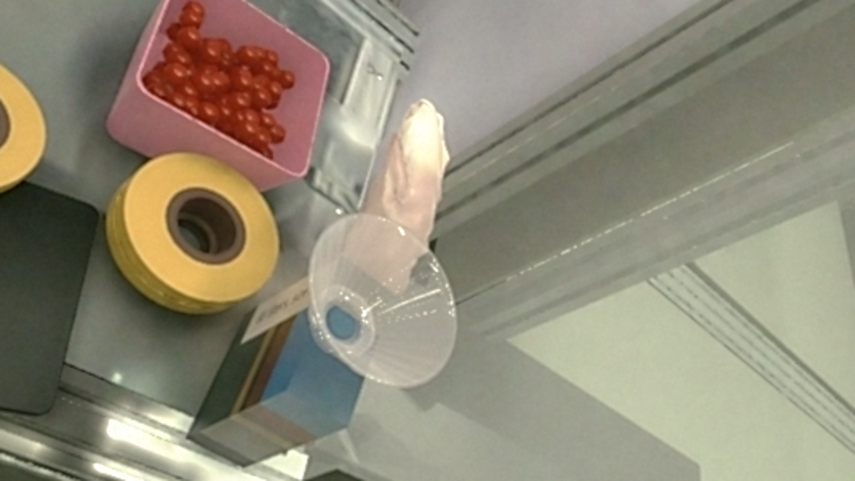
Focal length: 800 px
- The clear dripper @ (397, 270) to the thick yellow ring @ (226, 274), how far in mm? Format: JSON
- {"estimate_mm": 131}
- The thick yellow ring @ (226, 274) less wide than 60 millimeters? Format: JSON
- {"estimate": false}
- Work out whether the yellow ring @ (3, 119) or the pink bin is the more distant one. Format: JSON
- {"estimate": "pink bin"}
- For this image, determine the depth of the thick yellow ring @ (226, 274). [mm] Format: JSON
- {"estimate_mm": 572}
